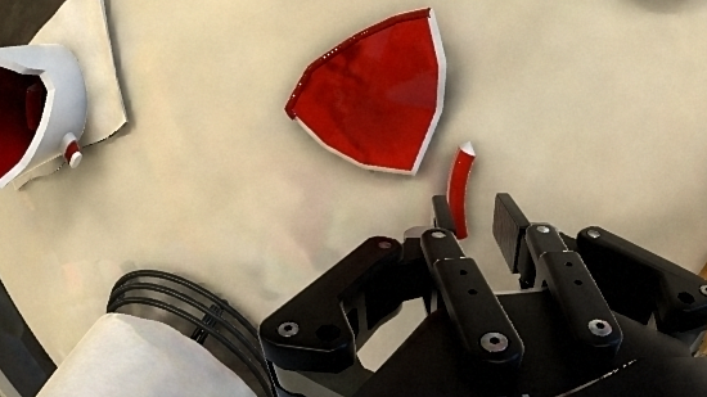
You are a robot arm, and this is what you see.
**Question:** Robot, how far are your fingertips from the large red mug shard seen at x=359, y=94 (metres)? Digits only.
**Answer:** 0.082

**Question:** how much do we translate the arm in the plane normal to the approach direction to target the small red mug shard seen at x=459, y=165
[metres] Digits only. Positive means left and down.
**Answer:** (0.002, -0.017)

**Question:** The folded paper towel sheet seen at x=81, y=25: offset from the fingertips, in the hand frame (metres)? Digits only. Positive means left and down and forward.
**Answer:** (0.245, -0.114, 0.030)

**Question:** How much left-right adjustment before the fingers are lined up with the point at x=55, y=292 (metres)? Digits only. Count left as positive.
**Answer:** 0.382

